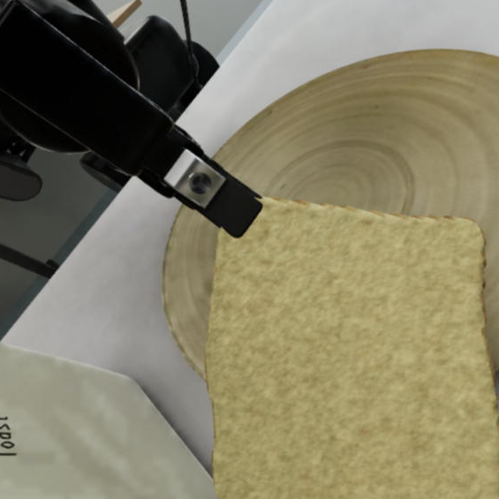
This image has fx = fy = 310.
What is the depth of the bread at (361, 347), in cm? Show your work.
Physical span: about 10.5 cm
Edges: (204, 347), (489, 347)
Span in the image = 489 - 204 = 285 px
Distance from the camera = focal length * physical span / span in the image = 310 * 10.5 / 285 = 11.4 cm
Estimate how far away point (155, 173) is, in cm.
12.8
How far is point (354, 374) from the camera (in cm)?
11.4
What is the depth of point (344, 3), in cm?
43.9
